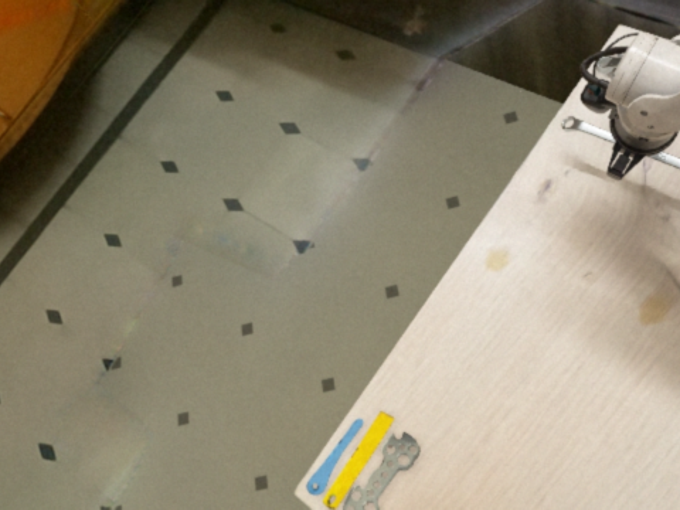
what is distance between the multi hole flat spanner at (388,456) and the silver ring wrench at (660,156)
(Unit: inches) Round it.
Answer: approx 22 inches
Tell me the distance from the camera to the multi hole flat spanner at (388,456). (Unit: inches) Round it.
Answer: Estimated at 40 inches.
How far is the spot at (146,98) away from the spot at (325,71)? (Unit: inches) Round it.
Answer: Close to 26 inches.
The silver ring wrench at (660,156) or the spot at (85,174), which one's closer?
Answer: The silver ring wrench at (660,156) is the nearer one.
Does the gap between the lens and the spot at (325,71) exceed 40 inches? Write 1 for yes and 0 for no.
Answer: 1
